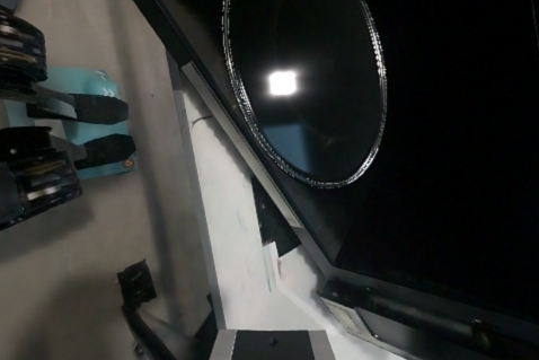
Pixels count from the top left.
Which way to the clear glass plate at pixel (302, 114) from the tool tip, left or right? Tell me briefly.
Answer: It's right for the clear glass plate at pixel (302, 114).
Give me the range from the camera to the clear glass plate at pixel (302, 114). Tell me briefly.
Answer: Looks like 39.7cm.
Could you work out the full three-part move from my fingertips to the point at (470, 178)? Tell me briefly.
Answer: It's 28.5cm to the right, 4.0cm up and 32.6cm forward.
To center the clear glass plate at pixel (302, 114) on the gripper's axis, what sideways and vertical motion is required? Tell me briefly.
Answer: Move the gripper 4.5cm to the right and 12.8cm up.
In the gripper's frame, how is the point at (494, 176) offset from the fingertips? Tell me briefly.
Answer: Go 30.5cm to the right, 4.3cm up and 31.0cm forward.
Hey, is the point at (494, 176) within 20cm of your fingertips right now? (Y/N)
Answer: N
